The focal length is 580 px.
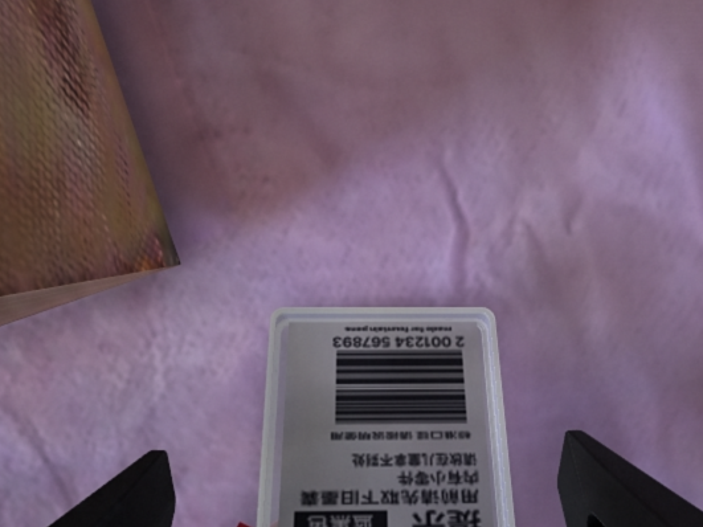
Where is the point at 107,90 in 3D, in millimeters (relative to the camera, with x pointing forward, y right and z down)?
(126, -52, -37)

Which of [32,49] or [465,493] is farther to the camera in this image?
[465,493]

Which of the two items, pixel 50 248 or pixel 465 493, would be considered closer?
pixel 50 248

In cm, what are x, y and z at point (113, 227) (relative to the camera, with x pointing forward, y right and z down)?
(10.8, -4.3, -0.7)

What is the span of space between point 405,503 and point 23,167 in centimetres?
9.0

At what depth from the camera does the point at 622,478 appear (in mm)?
87

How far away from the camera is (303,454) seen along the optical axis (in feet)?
0.399

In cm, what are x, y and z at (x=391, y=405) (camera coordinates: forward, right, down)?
(12.5, 0.9, 3.0)

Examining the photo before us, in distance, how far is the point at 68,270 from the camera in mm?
88

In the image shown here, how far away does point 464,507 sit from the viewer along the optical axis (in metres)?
0.117

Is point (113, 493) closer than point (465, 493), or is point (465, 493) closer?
point (113, 493)

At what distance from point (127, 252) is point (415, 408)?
66 mm

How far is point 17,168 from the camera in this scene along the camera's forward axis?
0.271 feet

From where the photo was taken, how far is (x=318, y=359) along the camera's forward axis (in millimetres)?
129

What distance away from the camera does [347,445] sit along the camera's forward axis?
0.122m

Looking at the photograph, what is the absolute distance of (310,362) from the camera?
129 millimetres

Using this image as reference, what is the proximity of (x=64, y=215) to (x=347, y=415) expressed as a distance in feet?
0.220

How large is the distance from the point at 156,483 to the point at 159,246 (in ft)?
0.160

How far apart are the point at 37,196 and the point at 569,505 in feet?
0.338

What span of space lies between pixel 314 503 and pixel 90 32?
0.109m

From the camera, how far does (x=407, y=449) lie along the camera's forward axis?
0.399 ft
